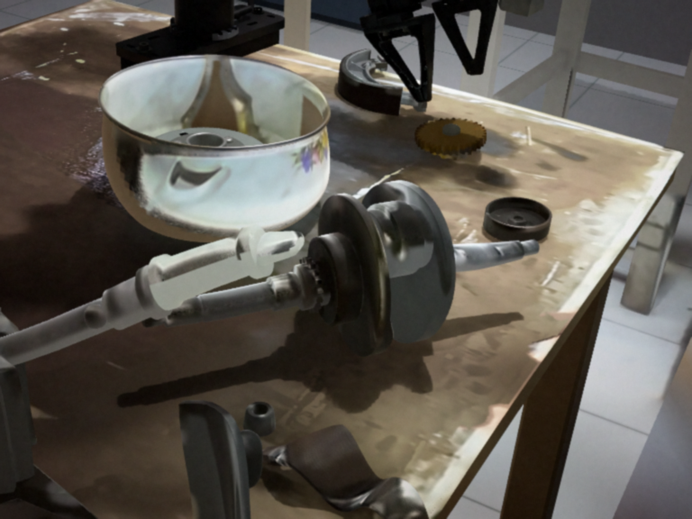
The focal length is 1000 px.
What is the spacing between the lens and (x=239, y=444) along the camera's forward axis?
39.2 centimetres

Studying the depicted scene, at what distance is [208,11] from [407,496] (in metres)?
0.657

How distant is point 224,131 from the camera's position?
2.697 feet

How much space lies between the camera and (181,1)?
1025 mm

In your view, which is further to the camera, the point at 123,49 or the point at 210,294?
the point at 123,49

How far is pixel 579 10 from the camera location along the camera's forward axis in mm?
2470

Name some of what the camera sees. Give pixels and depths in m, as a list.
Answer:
- steel crankshaft (351, 284): 0.591 m
- dark round cap (519, 226): 0.768 m
- enamel bowl (176, 95): 0.837 m
- twisted dark metal strip (333, 462): 0.530 m
- yellow gear (453, 138): 0.889 m
- brake shoe (382, 99): 0.965 m

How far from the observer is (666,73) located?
8.008 feet

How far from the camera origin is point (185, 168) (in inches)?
27.20

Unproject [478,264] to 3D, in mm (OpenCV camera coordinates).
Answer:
(87, 3, 654)

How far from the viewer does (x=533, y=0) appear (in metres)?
0.802

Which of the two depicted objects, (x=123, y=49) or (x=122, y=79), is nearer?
(x=122, y=79)

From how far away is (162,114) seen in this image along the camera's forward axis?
0.837m

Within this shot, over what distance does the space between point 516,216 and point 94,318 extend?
1.421ft

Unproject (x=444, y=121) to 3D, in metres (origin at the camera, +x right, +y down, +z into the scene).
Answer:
(0.091, -0.128, 0.922)

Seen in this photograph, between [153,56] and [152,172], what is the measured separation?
1.077ft

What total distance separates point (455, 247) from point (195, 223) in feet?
0.624

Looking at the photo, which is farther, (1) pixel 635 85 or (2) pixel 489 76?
(1) pixel 635 85
